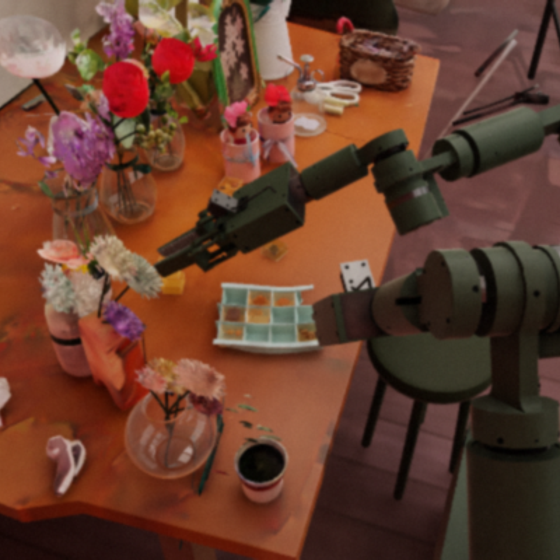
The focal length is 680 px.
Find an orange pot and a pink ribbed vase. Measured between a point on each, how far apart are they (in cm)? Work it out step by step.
Orange pot: at (102, 336), depth: about 72.9 cm
Pink ribbed vase: at (67, 298), depth: about 72.1 cm
Gap across the image: about 5.4 cm
Depth gap = 72.9 - 72.1 = 0.8 cm
Total distance = sqrt(gap across the image^2 + depth gap^2) = sqrt(5.4^2 + 0.8^2) = 5.5 cm
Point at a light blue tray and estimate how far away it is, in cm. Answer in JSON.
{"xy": [263, 336], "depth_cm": 91.1}
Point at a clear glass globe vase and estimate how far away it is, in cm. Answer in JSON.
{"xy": [153, 440], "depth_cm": 70.3}
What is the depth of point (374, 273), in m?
1.017
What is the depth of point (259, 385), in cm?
85.5
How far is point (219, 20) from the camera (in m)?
1.164
